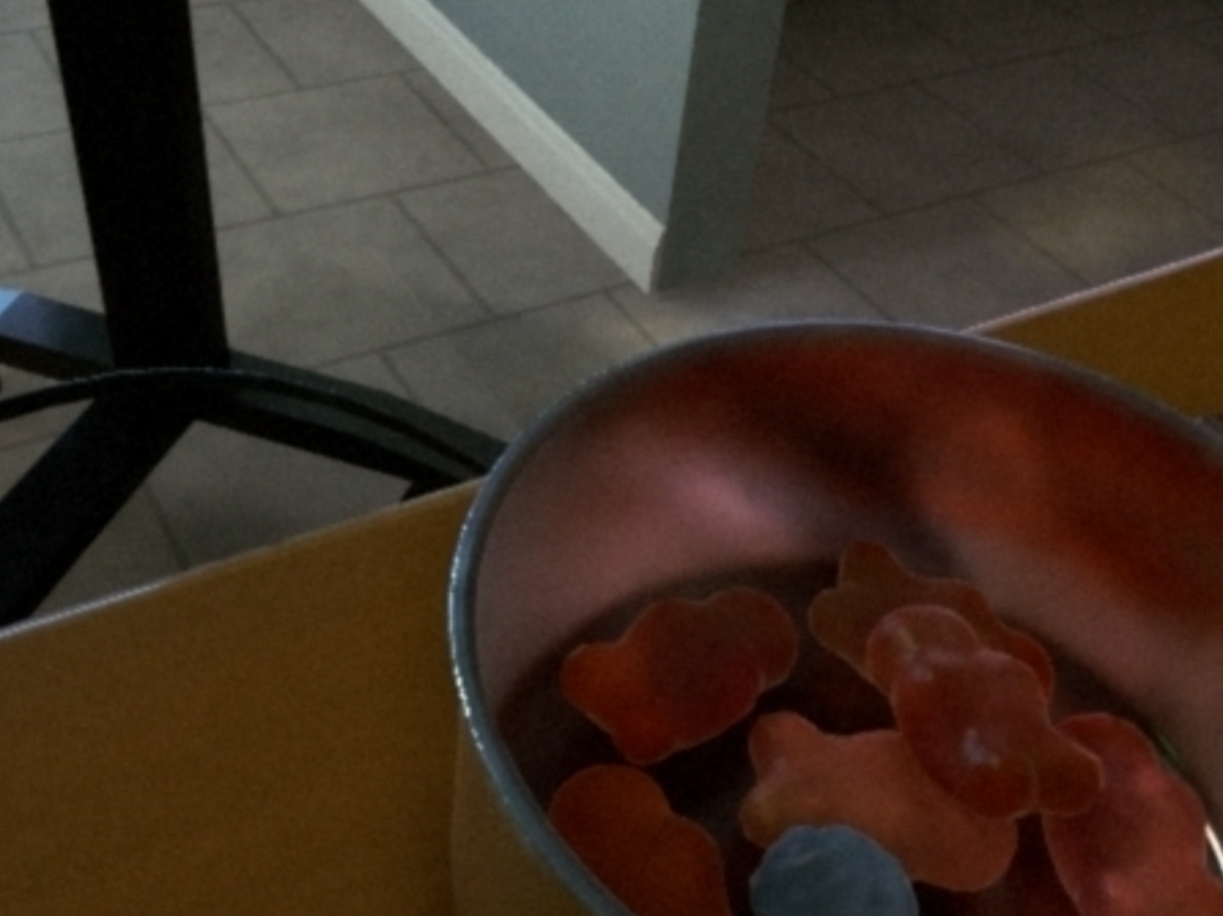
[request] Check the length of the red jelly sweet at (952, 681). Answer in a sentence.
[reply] It's about 2.1 cm long.
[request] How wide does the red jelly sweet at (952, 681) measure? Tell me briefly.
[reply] roughly 1.3 cm
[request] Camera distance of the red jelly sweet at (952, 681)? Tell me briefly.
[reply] 11.3 cm from the camera.
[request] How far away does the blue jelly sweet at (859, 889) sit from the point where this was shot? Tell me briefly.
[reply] 10.4 cm.
